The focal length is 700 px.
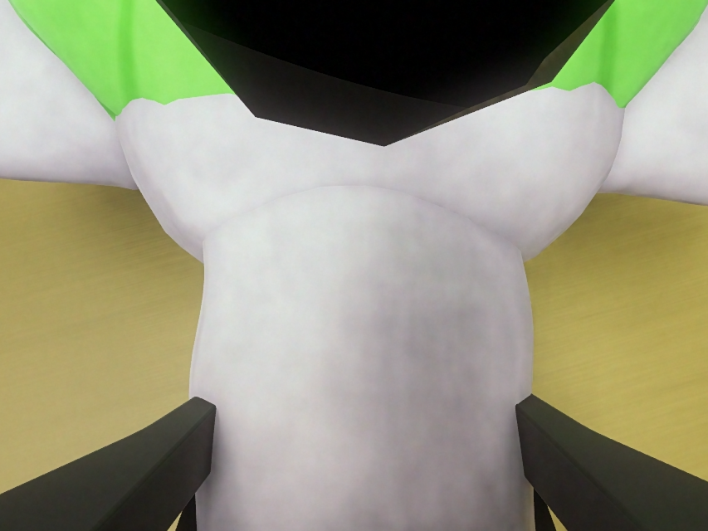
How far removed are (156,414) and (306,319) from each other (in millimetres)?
239

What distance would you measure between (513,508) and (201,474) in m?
0.045

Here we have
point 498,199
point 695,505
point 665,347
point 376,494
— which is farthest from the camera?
point 665,347

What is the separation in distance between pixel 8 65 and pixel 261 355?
0.269 ft

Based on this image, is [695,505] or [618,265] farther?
[618,265]

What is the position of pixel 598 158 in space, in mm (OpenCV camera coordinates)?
(45, -19, 126)

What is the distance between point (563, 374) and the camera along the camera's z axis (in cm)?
32.5

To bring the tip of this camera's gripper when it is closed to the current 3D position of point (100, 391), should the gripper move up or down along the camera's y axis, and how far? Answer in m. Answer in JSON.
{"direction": "down", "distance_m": 0.032}

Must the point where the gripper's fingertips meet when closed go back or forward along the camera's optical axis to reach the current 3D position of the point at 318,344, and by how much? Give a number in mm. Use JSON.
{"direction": "back", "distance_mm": 28}

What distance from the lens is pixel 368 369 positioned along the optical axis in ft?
0.330

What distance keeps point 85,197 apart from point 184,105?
10.23 inches

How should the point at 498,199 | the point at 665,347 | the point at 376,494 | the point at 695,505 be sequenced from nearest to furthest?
the point at 695,505, the point at 376,494, the point at 498,199, the point at 665,347

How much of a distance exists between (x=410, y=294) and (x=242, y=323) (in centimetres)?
2.7

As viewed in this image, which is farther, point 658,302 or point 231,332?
point 658,302

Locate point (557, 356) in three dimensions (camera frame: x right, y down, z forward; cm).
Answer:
(9.6, 4.3, 32.8)

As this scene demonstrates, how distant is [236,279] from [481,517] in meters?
0.054

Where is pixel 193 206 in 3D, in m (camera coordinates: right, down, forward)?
(-0.028, -0.010, 0.122)

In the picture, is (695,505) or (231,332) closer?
(695,505)

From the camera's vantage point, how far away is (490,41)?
0.022 meters

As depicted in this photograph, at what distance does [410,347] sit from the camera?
0.335 ft

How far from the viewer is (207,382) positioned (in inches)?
4.37

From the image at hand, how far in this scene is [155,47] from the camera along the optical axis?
4.31 inches

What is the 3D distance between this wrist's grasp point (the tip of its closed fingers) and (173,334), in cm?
21.8

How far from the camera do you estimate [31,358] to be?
0.328m

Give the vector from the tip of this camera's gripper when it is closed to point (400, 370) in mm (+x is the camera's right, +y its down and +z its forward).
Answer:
(5, -11, -30)

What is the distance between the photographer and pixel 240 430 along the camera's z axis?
10.3 centimetres

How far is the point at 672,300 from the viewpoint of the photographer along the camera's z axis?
335 mm
